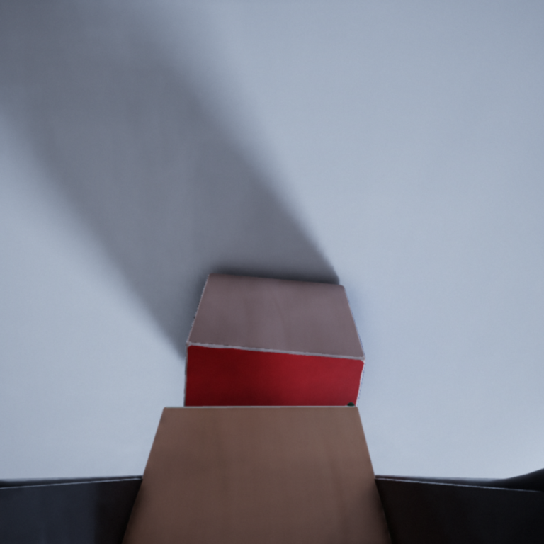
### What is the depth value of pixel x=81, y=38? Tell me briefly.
Around 13.0 centimeters.

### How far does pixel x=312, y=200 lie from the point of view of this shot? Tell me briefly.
Around 14.5 centimeters.

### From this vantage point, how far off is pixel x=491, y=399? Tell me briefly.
Looks like 16.9 centimeters.

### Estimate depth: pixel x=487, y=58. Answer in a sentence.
It's about 13.1 centimeters away.

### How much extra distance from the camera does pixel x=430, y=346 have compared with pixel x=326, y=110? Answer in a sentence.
Depth difference is 2.6 centimeters.

